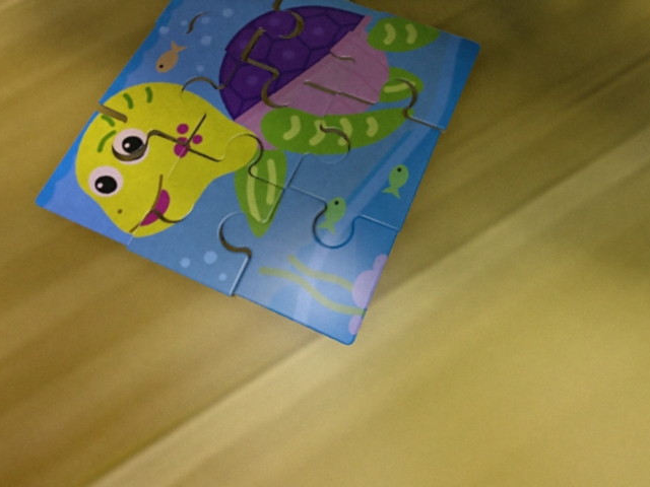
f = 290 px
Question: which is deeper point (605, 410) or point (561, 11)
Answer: point (561, 11)

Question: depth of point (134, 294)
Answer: 73 millimetres

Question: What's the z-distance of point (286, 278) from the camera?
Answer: 69 millimetres

